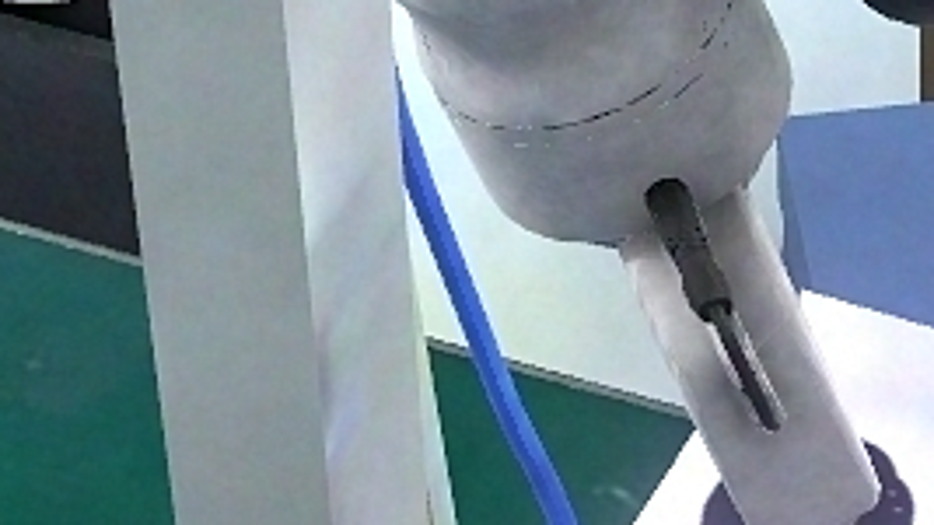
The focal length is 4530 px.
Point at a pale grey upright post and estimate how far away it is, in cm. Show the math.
Pixel: (236, 134)
Endpoints: (126, 139), (398, 108)
Size in the image = sqrt((398 - 126)**2 + (139 - 108)**2) = 274 px
Real size ~ 6.4 cm
Distance from the camera = focal length * real size / size in the image = 4530 * 6.4 / 274 = 105.8 cm
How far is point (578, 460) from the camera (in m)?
1.423
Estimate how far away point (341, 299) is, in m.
1.011
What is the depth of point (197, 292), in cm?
101.2
